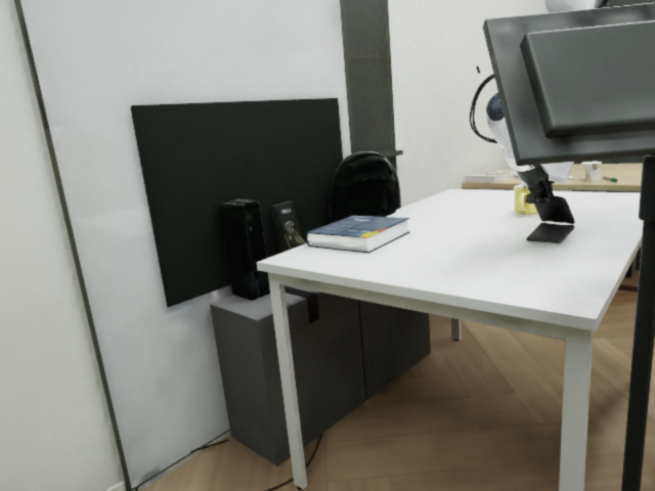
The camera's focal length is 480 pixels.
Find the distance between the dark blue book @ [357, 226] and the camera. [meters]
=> 1.37 m.
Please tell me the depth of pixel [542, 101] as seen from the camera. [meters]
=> 0.57 m.
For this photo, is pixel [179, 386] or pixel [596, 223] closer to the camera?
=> Pixel [596, 223].
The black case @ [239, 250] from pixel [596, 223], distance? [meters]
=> 1.06 m.
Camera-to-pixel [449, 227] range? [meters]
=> 1.45 m.
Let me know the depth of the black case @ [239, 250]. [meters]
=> 1.55 m.
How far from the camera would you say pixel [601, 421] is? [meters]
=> 1.62 m.
